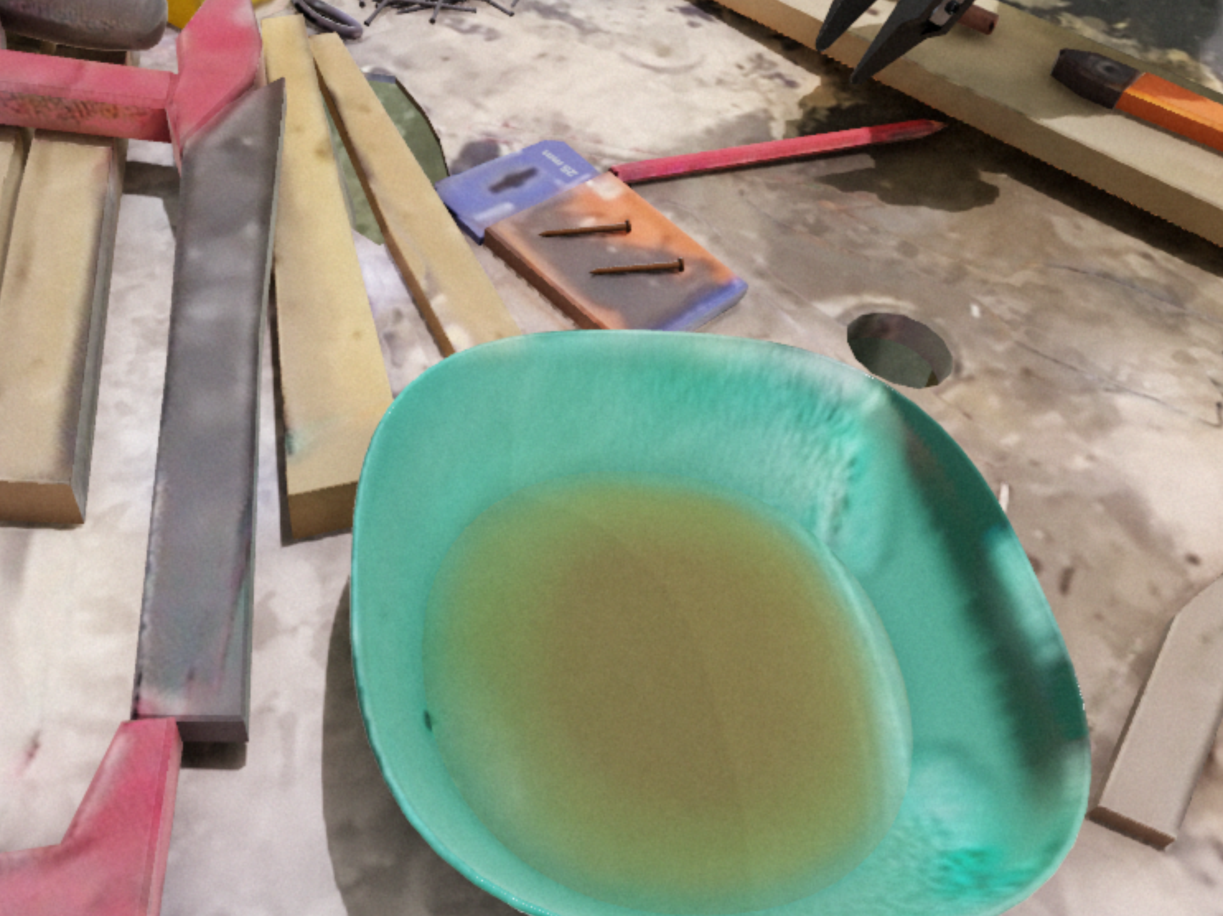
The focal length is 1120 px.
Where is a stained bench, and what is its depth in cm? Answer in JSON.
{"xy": [907, 335], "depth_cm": 43.7}
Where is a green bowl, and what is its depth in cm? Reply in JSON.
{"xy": [536, 585], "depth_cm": 31.3}
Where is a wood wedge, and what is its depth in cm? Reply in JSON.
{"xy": [1126, 796], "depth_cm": 30.1}
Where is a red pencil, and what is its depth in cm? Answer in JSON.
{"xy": [673, 163], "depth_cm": 46.8}
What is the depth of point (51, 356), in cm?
35.0
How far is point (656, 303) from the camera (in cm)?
41.0
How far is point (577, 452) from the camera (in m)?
0.34
